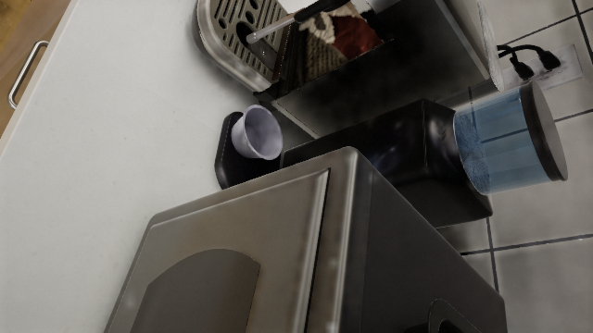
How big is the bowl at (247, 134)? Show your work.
True span ≈ 7.2 cm
Edges: (257, 104), (257, 158)
Span in pixels = 158 − 104 = 54 px
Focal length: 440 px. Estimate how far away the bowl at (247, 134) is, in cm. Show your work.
Distance from the camera = focal length × true span ÷ span in pixels = 440 × 7.2 ÷ 54 = 58.7 cm
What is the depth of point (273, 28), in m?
0.568
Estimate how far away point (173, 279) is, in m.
0.348
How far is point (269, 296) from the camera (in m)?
0.270
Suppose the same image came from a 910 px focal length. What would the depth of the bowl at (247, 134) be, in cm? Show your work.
Distance from the camera = focal length × true span ÷ span in pixels = 910 × 7.2 ÷ 54 = 121.3 cm
